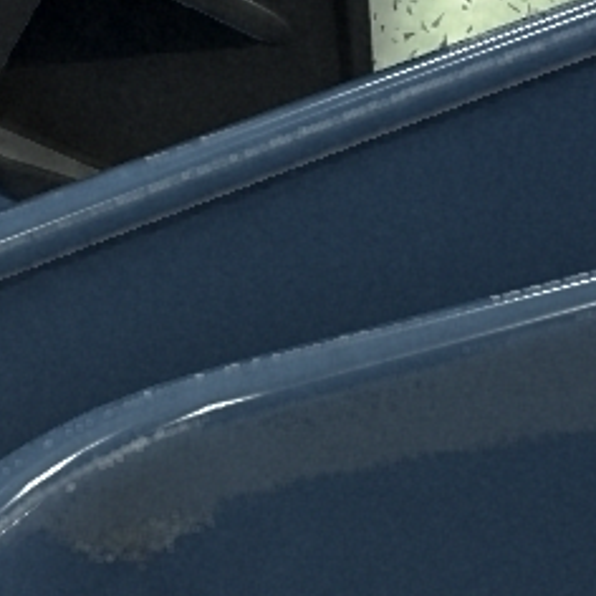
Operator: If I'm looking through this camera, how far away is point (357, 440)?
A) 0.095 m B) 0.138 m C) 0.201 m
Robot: C)
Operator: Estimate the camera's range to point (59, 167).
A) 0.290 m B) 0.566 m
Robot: A)
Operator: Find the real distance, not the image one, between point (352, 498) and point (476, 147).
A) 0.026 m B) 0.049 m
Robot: B)
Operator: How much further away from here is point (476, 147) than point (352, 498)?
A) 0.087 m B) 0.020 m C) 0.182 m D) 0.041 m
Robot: D)
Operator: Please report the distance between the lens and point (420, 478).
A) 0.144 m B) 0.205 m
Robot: B)
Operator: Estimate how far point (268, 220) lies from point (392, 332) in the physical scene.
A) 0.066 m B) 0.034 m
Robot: B)
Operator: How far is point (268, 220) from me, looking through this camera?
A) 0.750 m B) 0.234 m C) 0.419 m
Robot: B)
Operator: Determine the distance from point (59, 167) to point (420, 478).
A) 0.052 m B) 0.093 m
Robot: B)
